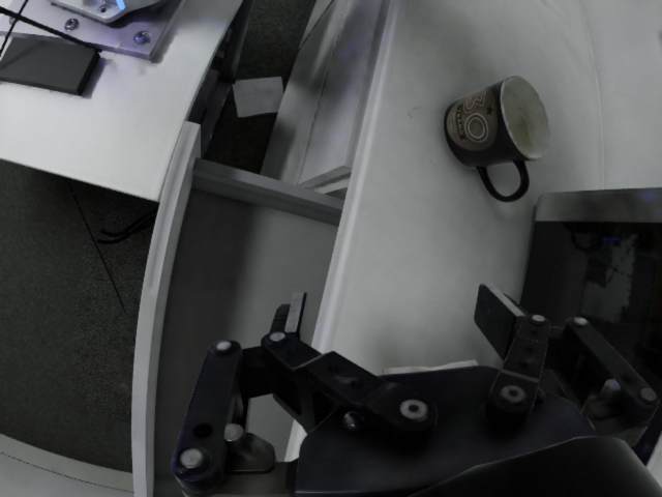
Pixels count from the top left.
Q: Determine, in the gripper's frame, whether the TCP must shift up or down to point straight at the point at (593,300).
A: down
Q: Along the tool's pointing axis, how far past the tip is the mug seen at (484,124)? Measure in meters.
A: approx. 0.147 m
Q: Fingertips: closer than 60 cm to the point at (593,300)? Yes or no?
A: yes
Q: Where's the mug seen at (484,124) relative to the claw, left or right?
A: right
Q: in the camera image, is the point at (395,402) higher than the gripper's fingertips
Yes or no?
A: no
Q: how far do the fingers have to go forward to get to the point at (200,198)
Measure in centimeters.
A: approx. 27.0 cm
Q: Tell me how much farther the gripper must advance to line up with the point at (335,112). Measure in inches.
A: approx. 12.4 in
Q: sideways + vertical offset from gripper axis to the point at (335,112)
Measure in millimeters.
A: 27 mm left, 129 mm up
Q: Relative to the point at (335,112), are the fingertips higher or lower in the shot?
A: lower
